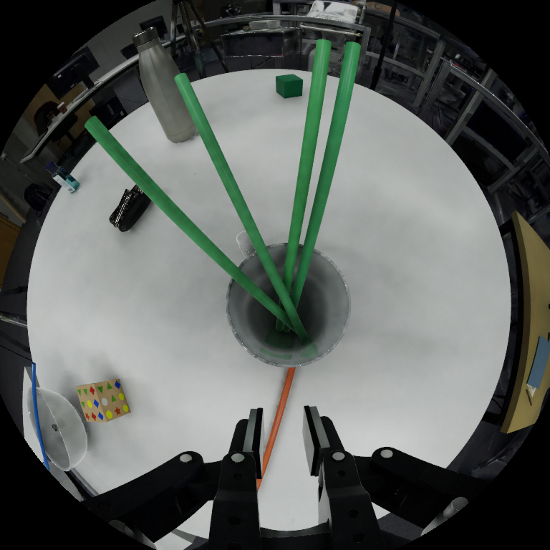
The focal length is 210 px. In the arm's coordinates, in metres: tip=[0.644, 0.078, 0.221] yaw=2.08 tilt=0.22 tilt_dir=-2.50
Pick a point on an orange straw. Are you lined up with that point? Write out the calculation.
Orange straw: at (287, 379)
Going straight down, the gripper lands at: (283, 376)
Gap right in the image ≈ 0.005 m
Gap up in the image ≈ -0.003 m
Image right, in the arm's axes = (cos(yaw), sin(yaw)) = (cos(2.08), sin(2.08)) = (-0.487, 0.873)
Image up, in the arm's axes = (-sin(yaw), cos(yaw)) = (-0.873, -0.487)
Move = gap right × image right + gap up × image up = 0.005 × (-0.487, 0.873) + (-0.003) × (-0.873, -0.487) = (0.000, 0.006) m
Target = tip + move = (0.644, 0.078) + (0.000, 0.006) = (0.644, 0.084) m
Length of the move = √(0.000² + 0.006²) = 0.006 m
Lined up (within 0.02 m)? 0.006 < 0.02, so yes
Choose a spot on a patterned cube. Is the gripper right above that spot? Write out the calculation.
Patterned cube: at (92, 401)
Going straight down, the gripper lands at: (283, 376)
Gap right in the image ≈ -0.243 m
Gap up in the image ≈ -0.062 m
Image right, in the arm's axes = (cos(yaw), sin(yaw)) = (cos(2.08), sin(2.08)) = (-0.487, 0.873)
Image up, in the arm's axes = (-sin(yaw), cos(yaw)) = (-0.873, -0.487)
Move = gap right × image right + gap up × image up = -0.243 × (-0.487, 0.873) + (-0.062) × (-0.873, -0.487) = (0.172, -0.182) m
Target = tip + move = (0.644, 0.078) + (0.172, -0.182) = (0.816, -0.104) m
Length of the move = √(0.172² + (-0.182)²) = 0.250 m
Lined up (within 0.02 m)? 0.250 ≥ 0.02, so no
